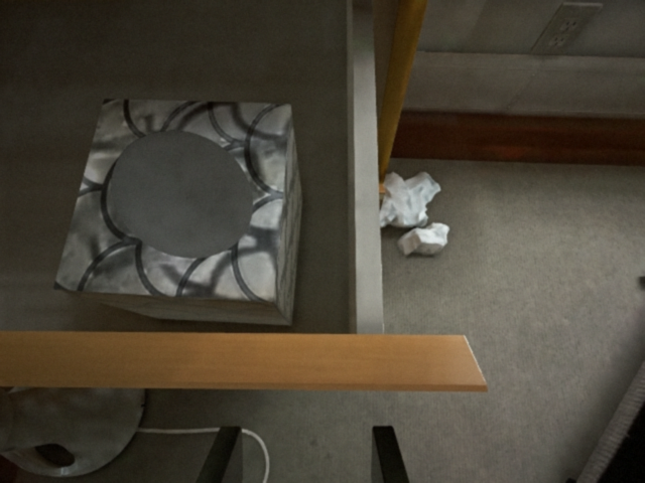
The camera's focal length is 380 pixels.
Which way should I jog the tool to line it up with pixel 196,231, left or right?
left
Pixel 162,66: how do the jaws need to move on all three axes to get there? (in millimeters) Leave out the unit. Count right and up and forward as positive.
(-154, 212, 273)
From the wrist camera view, is pixel 240,162 on the gripper's left side?
Yes.
What's the camera depth reading for pixel 240,162? (in millimeters) Leave out the unit.
202
